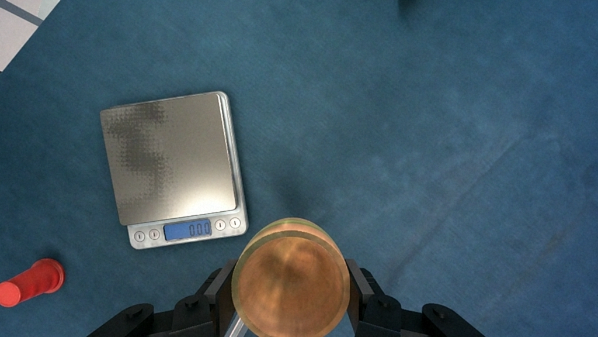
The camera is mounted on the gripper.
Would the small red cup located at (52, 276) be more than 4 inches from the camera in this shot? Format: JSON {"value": true}
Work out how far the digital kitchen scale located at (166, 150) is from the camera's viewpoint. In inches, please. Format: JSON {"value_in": 7.4}
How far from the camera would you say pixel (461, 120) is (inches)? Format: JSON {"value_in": 8.0}
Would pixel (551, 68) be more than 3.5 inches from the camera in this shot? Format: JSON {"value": true}
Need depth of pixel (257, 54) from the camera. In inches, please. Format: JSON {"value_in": 7.9}
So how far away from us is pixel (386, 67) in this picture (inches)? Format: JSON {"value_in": 7.9}
